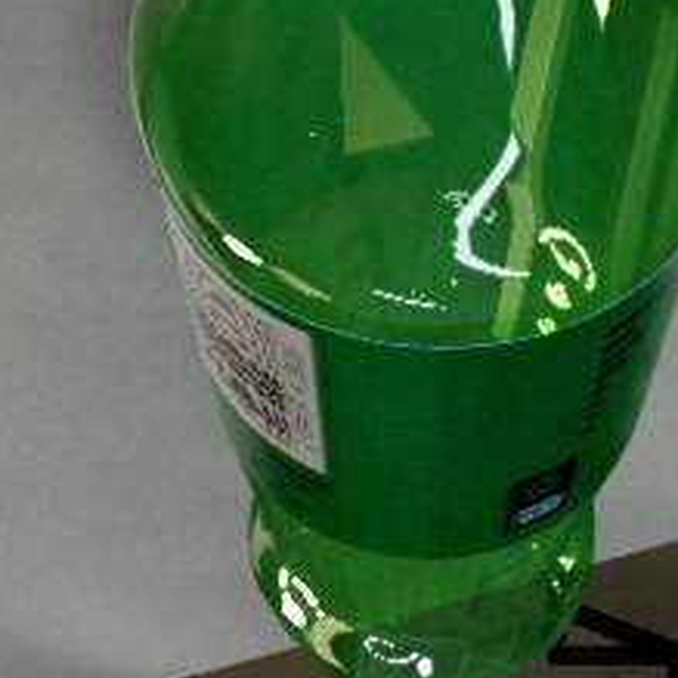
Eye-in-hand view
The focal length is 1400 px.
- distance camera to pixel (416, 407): 0.146 m
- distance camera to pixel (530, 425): 0.153 m
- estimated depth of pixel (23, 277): 0.260 m
